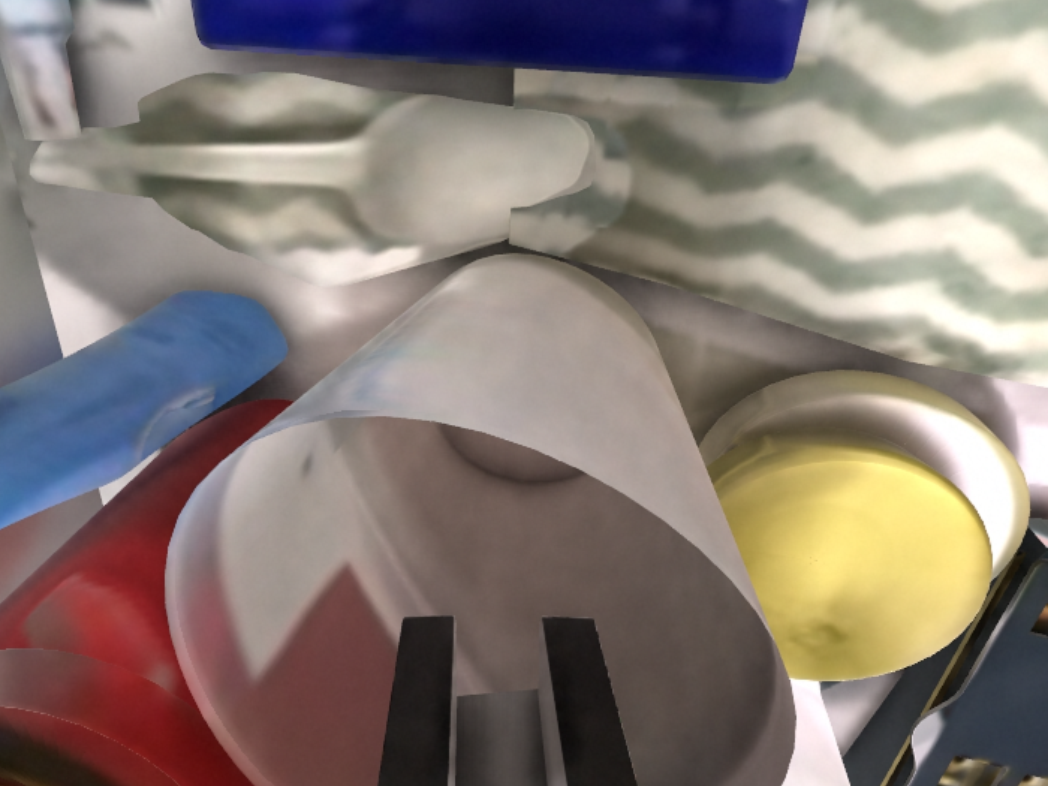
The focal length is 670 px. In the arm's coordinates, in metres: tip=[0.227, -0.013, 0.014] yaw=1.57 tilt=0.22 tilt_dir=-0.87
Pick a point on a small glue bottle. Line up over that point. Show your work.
Small glue bottle: at (35, 42)
Spot straight below the gripper: (548, 361)
Gap right in the picture ~ -0.119 m
Gap up in the picture ~ 0.075 m
Picture right, in the arm's axes = (cos(yaw), sin(yaw)) = (cos(1.57), sin(1.57)) = (0.001, 1.000)
Picture up, in the arm's axes = (-sin(yaw), cos(yaw)) = (-1.000, 0.001)
Move = gap right * picture right + gap up * picture up = -0.119 * (0.001, 1.000) + 0.075 * (-1.000, 0.001) = (-0.075, -0.119) m
Goal = tip + move = (0.227, -0.013) + (-0.075, -0.119) = (0.152, -0.132) m
Length of the move = sqrt((-0.075)**2 + (-0.119)**2) = 0.141 m
Already lined up (within 0.02 m)? 0.141 >= 0.02, so no
